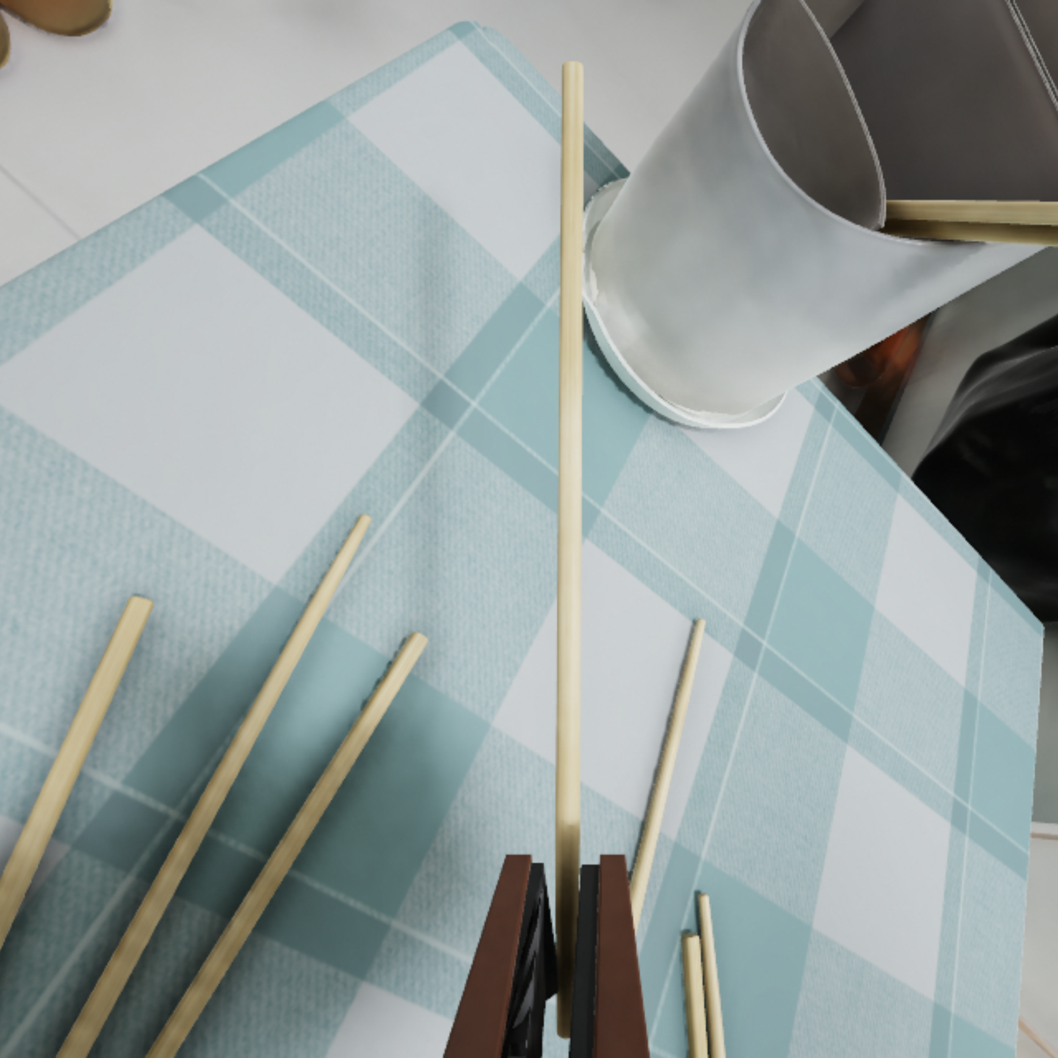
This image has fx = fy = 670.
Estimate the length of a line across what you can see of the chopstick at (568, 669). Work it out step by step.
True size ~ 20.3 cm
Edges: (566, 1039), (572, 61)
Size in pixels = sqrt((572 - 566)**2 + (1039 - 61)**2) = 978 px
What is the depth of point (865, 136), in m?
0.20
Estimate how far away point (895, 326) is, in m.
0.23
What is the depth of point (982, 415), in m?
0.53
